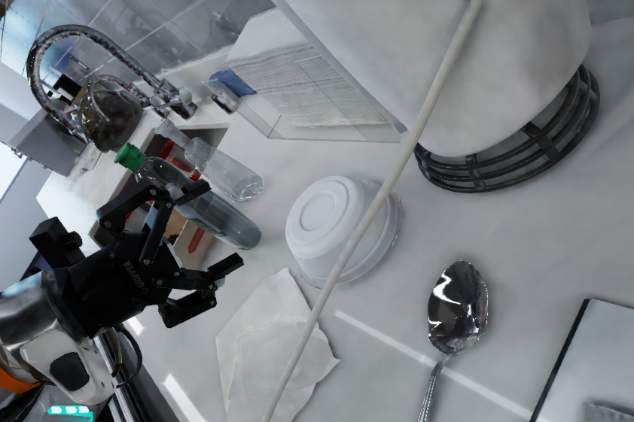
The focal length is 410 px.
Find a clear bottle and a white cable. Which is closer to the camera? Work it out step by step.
Clear bottle: at (233, 174), depth ≈ 63.8 cm
White cable: at (385, 189), depth ≈ 30.6 cm
Comparison: 30.6 < 63.8
Closer to the camera: white cable
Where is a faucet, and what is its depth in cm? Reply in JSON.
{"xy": [65, 33], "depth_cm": 92.5}
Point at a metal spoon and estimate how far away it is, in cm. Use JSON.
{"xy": [464, 292], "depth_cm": 34.7}
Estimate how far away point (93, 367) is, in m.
0.350
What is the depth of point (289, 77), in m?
0.539
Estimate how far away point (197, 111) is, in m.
1.100
